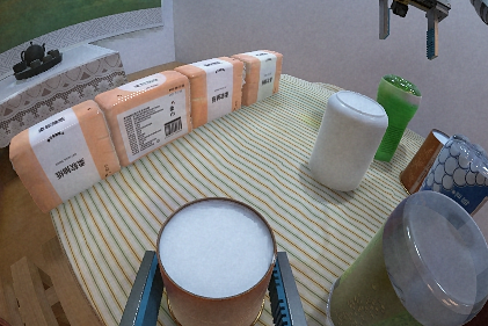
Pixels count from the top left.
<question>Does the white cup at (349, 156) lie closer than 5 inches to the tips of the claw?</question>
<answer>no</answer>
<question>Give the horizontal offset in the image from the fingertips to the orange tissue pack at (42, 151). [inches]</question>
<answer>6.8 inches to the left</answer>
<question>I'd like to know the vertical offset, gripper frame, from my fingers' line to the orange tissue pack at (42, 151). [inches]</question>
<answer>1.8 inches up</answer>
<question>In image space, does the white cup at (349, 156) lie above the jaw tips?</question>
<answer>yes</answer>
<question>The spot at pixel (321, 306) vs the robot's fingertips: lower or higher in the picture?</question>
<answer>lower</answer>
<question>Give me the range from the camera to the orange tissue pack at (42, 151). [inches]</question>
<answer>about 6.6 inches</answer>
